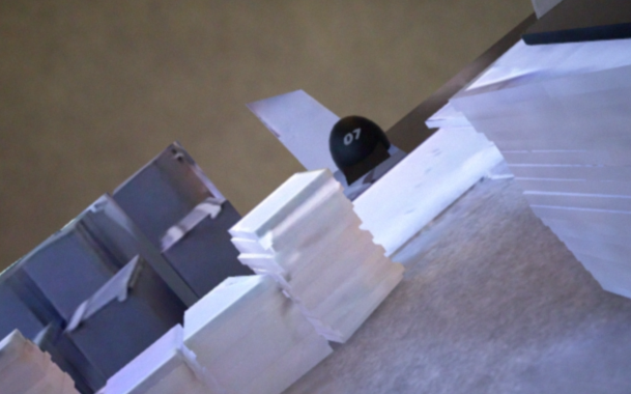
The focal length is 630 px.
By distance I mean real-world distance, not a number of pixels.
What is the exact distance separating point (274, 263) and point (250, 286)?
0.133 ft

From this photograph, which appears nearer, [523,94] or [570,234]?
[523,94]

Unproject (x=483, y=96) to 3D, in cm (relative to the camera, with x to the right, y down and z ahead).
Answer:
(9.8, -5.8, 37.1)

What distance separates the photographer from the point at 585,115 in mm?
307

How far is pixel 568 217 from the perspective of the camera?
38.9cm

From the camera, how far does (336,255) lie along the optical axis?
649 mm

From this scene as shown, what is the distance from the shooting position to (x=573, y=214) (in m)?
0.381

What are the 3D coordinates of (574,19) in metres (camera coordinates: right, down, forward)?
(0.137, -0.094, 0.336)

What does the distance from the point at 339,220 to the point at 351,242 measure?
0.029 m

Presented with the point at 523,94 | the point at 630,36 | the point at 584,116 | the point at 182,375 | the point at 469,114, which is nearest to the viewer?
the point at 630,36

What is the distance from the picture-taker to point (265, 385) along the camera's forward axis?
2.102 ft

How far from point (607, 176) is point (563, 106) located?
0.162 feet

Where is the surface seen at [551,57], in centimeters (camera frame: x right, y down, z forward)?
(12.6, -7.4, 33.7)

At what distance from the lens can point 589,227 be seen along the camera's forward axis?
382mm

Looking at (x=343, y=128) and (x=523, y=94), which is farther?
(x=343, y=128)

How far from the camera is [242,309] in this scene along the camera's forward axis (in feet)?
2.059

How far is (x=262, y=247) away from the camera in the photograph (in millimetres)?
605

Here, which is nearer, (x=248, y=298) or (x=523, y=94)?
(x=523, y=94)

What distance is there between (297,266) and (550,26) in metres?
0.345

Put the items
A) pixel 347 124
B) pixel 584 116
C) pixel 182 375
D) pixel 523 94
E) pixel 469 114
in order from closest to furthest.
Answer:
pixel 584 116 → pixel 523 94 → pixel 469 114 → pixel 182 375 → pixel 347 124

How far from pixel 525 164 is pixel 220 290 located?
40.5 cm

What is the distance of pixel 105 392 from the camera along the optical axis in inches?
26.41

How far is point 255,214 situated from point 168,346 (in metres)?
0.164
